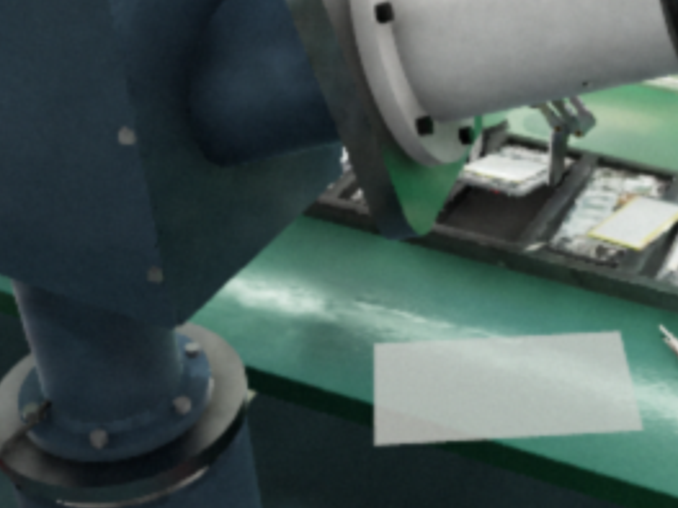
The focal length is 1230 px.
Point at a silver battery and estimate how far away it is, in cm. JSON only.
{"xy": [632, 228], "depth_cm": 112.1}
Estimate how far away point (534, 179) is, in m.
1.14
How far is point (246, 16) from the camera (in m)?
0.54
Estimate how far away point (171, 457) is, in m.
0.74
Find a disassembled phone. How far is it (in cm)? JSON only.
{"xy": [576, 238], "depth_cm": 111.6}
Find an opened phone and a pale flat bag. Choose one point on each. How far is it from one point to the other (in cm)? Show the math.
Opened phone: pixel (527, 168), depth ≈ 117.0 cm
Pale flat bag: pixel (493, 400), depth ≈ 97.0 cm
Offset in the image plane ≈ 20.5 cm
Depth offset = 117.0 − 97.0 = 20.0 cm
Straight-line distance = √(offset in the image plane² + depth offset²) = √(20.5² + 20.0²) = 28.6 cm
